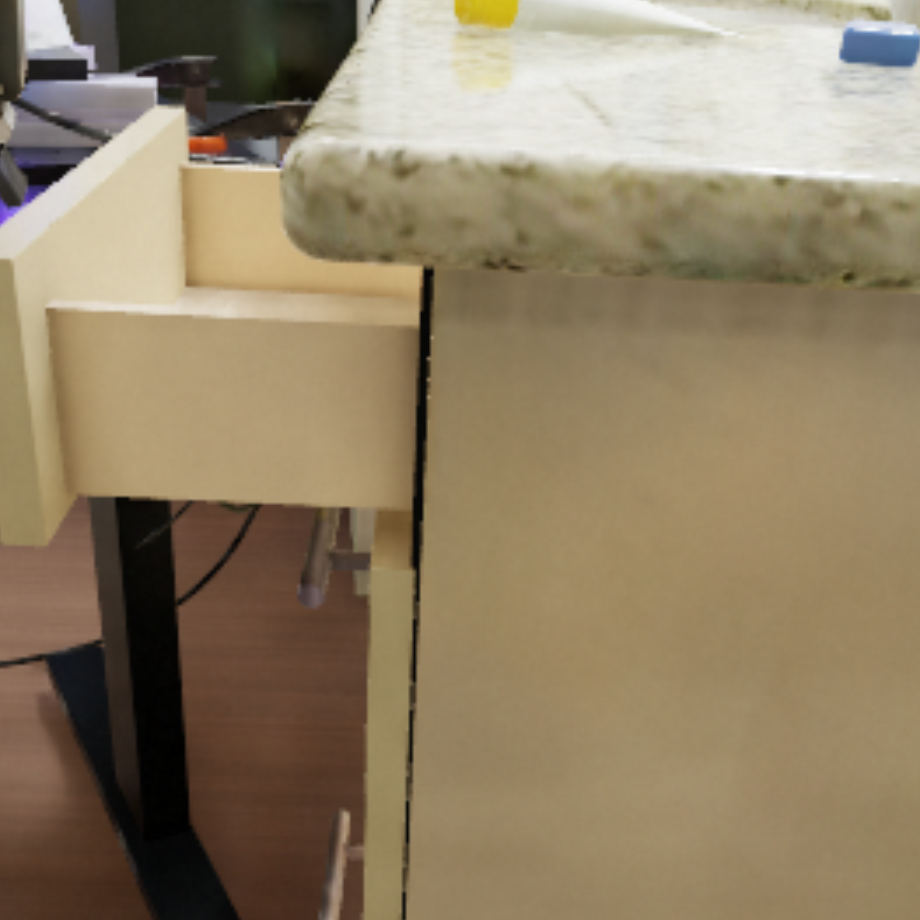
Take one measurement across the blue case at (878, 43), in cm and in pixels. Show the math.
Physical span ~ 3.8 cm
Edge pixels: (843, 40), (919, 47)
Span in the image = sqrt((919 - 843)**2 + (47 - 40)**2) = 76 px
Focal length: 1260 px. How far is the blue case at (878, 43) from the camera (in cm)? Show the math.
Distance = focal length * physical span / span in the image = 1260 * 3.8 / 76 = 63.0 cm
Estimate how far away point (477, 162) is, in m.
0.38
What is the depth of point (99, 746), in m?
1.38
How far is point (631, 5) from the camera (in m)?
0.70
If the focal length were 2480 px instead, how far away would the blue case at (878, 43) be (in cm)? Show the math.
Distance = focal length * physical span / span in the image = 2480 * 3.8 / 76 = 124.0 cm
